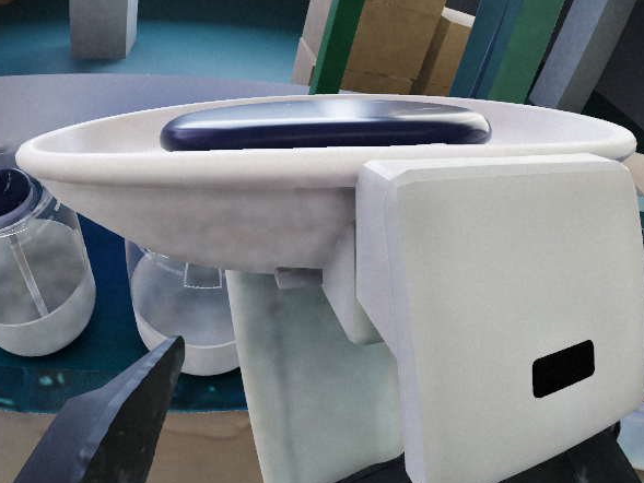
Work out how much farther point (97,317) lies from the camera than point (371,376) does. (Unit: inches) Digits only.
14.2
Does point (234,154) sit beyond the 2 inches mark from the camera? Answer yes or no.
No.
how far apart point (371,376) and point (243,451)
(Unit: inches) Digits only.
13.9
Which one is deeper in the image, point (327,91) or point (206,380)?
point (327,91)
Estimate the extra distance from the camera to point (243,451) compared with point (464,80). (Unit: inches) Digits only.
5.7
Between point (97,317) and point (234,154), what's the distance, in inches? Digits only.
21.2
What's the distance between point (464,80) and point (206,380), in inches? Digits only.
16.1
